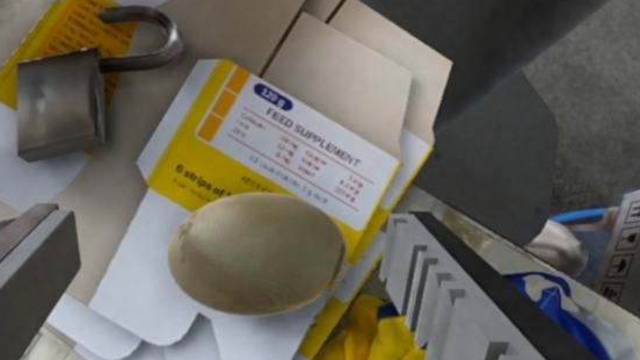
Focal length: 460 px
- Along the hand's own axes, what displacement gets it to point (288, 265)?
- 1.9 cm to the right / 5.0 cm down / 8.4 cm forward
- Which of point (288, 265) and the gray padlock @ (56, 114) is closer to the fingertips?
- point (288, 265)
